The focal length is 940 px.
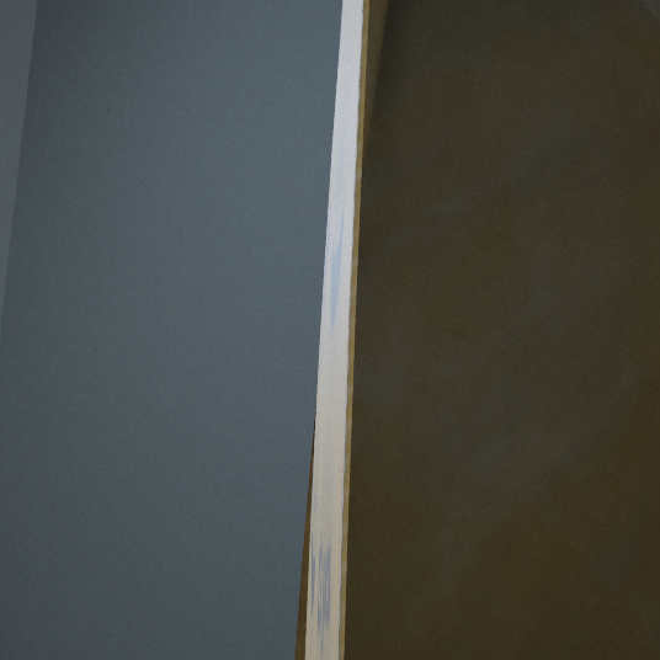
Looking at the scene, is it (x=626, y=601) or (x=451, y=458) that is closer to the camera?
(x=451, y=458)

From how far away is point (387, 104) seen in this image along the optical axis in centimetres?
23.2

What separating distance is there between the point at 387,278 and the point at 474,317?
30 mm

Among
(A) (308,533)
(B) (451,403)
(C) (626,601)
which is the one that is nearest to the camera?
(A) (308,533)

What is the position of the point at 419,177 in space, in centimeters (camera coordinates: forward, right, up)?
(23.8, 2.3, 3.8)

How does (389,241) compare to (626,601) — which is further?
(626,601)

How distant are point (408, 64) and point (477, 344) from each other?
75 mm

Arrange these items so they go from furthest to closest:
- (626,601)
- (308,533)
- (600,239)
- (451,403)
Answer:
(626,601) → (600,239) → (451,403) → (308,533)

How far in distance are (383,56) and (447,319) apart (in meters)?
0.068

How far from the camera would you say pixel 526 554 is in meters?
0.267

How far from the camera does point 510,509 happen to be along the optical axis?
0.263 metres

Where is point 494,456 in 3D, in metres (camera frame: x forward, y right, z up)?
(0.258, 0.045, -0.035)

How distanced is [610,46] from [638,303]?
0.243ft

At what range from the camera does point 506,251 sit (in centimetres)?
25.4

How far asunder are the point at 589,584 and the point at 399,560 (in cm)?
7.3

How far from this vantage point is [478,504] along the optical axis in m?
0.257

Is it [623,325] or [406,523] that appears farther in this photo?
[623,325]

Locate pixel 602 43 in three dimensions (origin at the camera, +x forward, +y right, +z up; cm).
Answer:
(26.2, 7.6, 7.9)

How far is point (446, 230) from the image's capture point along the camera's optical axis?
9.59 inches

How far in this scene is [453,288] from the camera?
9.70 inches

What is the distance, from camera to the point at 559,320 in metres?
0.265

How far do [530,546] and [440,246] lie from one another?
0.091 metres

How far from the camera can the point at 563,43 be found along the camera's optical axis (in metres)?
0.256
